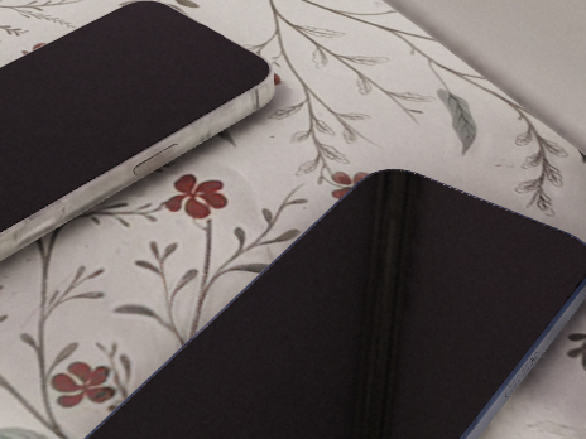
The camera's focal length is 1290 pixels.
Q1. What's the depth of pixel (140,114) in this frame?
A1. The depth at pixel (140,114) is 0.389 m.

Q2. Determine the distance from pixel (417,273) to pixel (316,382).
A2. The estimated distance from pixel (316,382) to pixel (417,273) is 0.047 m.

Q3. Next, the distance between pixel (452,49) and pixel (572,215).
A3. The direct distance between pixel (452,49) and pixel (572,215) works out to 0.225 m.

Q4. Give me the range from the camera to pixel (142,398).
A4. From the viewpoint of this photo, pixel (142,398) is 0.300 m away.

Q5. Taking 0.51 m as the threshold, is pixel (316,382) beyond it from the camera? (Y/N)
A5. N

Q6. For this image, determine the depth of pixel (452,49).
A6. In camera coordinates, pixel (452,49) has a depth of 0.149 m.

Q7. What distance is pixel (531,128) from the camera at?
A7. From where the picture was taken, pixel (531,128) is about 0.396 m away.

